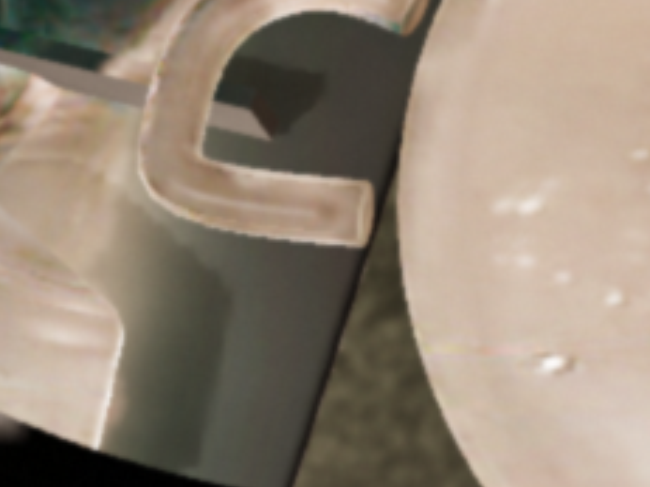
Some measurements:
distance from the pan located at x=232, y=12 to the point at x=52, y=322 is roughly 4.1 inches
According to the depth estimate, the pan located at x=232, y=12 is 18.4 inches from the camera.
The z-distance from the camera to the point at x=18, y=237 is 21.1 inches.
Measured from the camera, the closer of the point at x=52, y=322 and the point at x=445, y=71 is the point at x=445, y=71.
